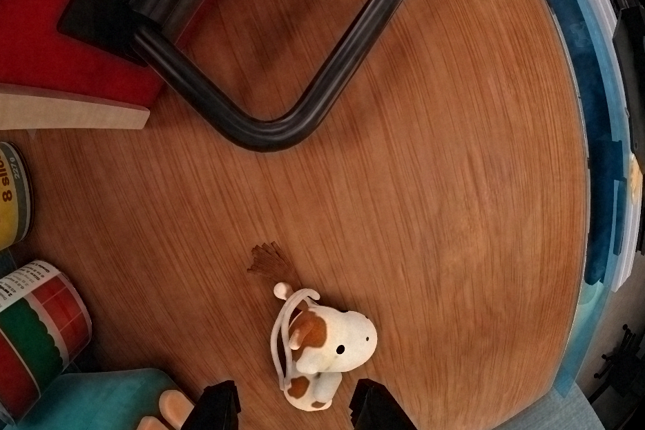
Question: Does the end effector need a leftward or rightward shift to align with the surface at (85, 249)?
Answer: left

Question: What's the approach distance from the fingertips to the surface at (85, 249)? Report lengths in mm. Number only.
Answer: 29

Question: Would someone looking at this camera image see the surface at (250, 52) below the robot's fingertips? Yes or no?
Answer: no

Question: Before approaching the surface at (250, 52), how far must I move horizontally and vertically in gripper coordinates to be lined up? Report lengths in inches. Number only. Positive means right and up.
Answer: (-0.7, 5.3)

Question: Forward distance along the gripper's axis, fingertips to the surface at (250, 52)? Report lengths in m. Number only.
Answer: 0.028

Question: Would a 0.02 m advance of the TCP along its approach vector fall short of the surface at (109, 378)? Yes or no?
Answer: no

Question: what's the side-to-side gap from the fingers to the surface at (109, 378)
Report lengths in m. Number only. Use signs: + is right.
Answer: -0.100

